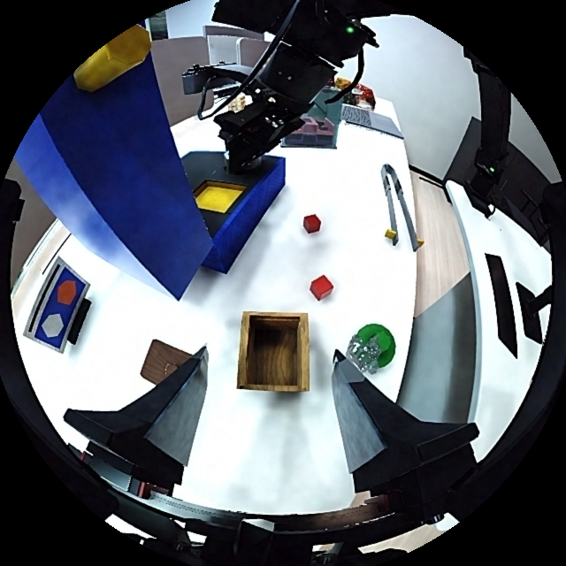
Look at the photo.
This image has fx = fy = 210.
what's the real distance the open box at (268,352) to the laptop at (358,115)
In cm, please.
approximately 80.3 centimetres
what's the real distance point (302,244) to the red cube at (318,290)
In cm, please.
approximately 6.7 centimetres
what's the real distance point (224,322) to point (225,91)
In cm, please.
approximately 137.1 centimetres
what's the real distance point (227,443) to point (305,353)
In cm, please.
approximately 9.8 centimetres
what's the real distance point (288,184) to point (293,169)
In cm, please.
approximately 5.0 centimetres
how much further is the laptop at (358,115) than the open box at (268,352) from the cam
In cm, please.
approximately 36.9 centimetres
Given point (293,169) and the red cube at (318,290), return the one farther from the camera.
point (293,169)
